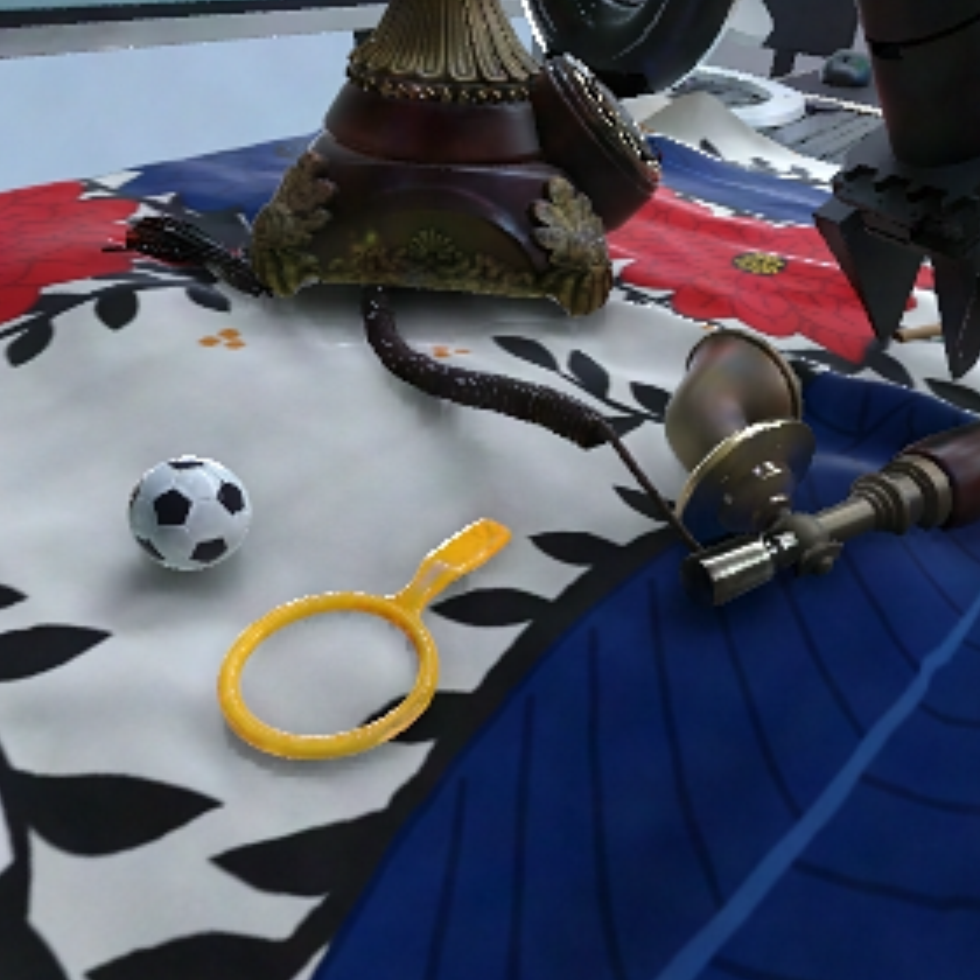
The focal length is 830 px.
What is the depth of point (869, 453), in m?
0.338
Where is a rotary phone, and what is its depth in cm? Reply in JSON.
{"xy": [372, 204], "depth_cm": 40.4}
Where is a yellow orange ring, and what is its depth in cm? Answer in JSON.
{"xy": [467, 544], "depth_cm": 28.2}
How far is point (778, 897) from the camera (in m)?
0.192
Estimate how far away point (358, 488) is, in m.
0.304
